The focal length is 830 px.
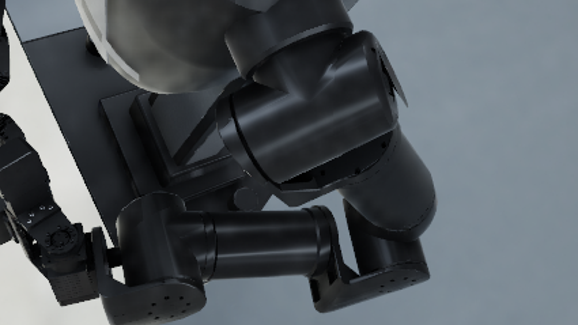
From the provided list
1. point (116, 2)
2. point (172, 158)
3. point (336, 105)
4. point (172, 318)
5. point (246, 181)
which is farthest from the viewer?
point (246, 181)

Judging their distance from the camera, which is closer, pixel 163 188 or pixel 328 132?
pixel 328 132

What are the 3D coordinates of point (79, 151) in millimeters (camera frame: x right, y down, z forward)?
(-406, -21, 1628)

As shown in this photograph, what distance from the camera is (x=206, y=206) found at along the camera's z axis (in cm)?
168.4

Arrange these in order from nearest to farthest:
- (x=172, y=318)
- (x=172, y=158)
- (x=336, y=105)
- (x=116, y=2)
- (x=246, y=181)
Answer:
(x=336, y=105) → (x=116, y=2) → (x=172, y=318) → (x=172, y=158) → (x=246, y=181)

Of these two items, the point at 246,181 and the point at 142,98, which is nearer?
the point at 142,98

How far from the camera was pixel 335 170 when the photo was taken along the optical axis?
2.365ft

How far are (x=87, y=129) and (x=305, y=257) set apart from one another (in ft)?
2.804

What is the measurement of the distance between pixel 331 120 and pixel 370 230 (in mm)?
291

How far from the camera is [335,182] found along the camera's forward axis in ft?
2.355

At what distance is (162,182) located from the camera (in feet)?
5.296

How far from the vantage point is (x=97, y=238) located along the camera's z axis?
0.850 meters

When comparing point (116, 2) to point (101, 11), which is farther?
point (101, 11)

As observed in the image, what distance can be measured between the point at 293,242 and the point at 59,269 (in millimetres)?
244

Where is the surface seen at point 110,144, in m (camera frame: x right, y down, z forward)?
(-0.351, -0.035, 1.652)

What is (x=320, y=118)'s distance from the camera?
0.646m

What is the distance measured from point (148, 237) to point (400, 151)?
0.906ft

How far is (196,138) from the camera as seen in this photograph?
1.423 metres

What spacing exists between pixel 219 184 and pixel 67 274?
2.767 feet

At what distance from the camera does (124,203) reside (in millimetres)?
1629

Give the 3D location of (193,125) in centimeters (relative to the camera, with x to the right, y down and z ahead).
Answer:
(-16.1, -6.2, 140.7)

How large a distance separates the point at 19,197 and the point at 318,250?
317 mm

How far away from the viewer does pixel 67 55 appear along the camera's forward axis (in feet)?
5.489
